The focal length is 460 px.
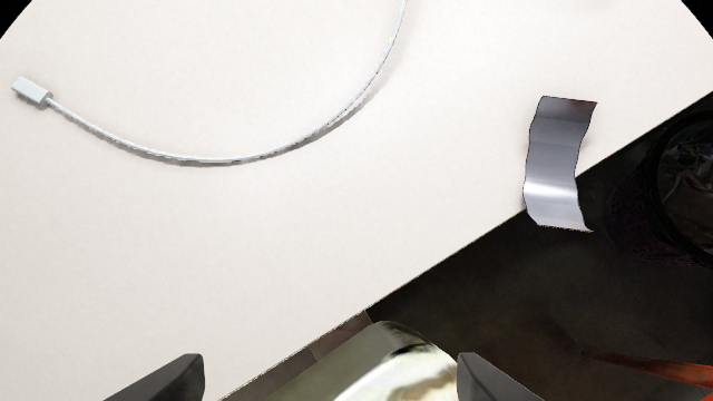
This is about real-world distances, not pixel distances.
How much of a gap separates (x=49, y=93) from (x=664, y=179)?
96.2 centimetres

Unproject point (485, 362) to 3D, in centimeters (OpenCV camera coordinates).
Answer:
(3.0, 3.7, 10.6)

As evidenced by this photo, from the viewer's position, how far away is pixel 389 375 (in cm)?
28.9

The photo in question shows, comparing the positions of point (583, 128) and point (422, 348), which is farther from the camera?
point (422, 348)

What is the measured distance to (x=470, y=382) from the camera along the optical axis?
0.10 m

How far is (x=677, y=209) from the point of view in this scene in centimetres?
74.2

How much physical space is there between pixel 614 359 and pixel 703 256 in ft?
0.75

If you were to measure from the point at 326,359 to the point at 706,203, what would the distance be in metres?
0.68

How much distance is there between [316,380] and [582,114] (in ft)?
0.89

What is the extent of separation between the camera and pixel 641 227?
874 mm

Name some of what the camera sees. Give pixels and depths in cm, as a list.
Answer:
- white charging cable [26, 85]: 28.1 cm
- dark trash bin [627, 248]: 95.0 cm

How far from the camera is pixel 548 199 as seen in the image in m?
0.26

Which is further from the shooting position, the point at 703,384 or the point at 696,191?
the point at 696,191

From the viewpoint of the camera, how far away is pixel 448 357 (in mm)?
295

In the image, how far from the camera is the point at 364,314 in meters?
0.46

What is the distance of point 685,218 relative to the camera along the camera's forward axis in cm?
74.1

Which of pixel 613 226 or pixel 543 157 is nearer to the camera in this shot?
pixel 543 157

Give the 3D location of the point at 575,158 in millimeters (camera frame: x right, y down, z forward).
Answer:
(126, -24, 265)
